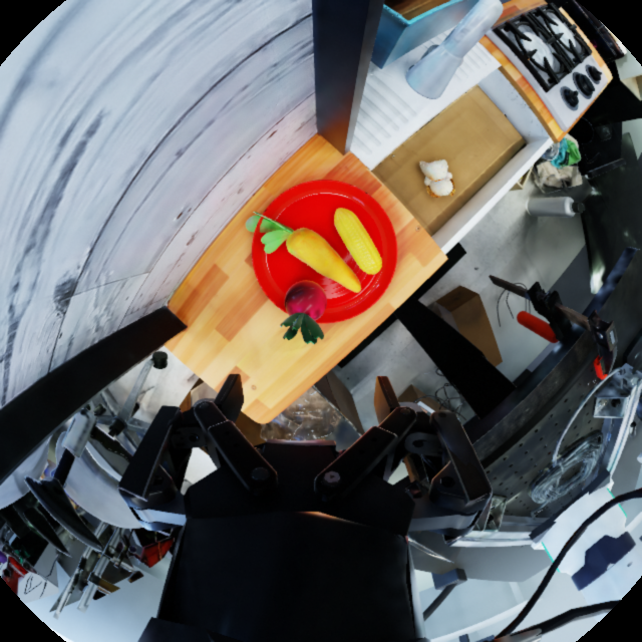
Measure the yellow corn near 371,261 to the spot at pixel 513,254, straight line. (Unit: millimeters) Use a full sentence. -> The yellow corn near 371,261 and the spot at pixel 513,254 are 909 mm apart.
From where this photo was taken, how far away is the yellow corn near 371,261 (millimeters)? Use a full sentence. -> Measured from the camera, the yellow corn near 371,261 is 328 mm away.
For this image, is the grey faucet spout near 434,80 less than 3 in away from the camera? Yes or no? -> No
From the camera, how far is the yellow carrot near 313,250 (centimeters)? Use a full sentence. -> Along the camera's viewing axis, the yellow carrot near 313,250 is 31.7 cm out.
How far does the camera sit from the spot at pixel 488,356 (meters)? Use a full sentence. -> Looking through the camera, the spot at pixel 488,356 is about 0.879 m away.
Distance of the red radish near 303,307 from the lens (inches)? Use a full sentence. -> Measured from the camera, the red radish near 303,307 is 12.8 in away.
